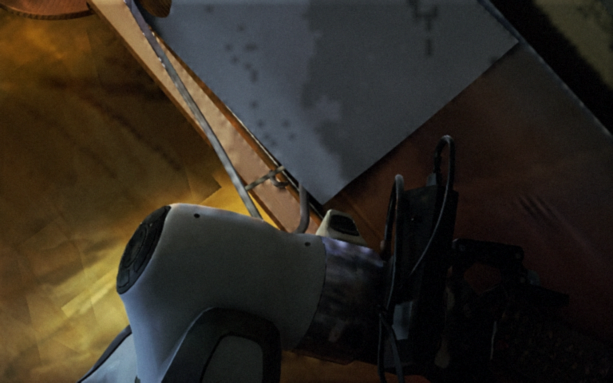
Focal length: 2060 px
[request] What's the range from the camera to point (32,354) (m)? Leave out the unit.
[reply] 2.05
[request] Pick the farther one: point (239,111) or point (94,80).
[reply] point (94,80)
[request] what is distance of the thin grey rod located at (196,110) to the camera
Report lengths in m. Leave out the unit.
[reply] 1.67
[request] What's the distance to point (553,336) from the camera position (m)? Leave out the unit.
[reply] 1.59
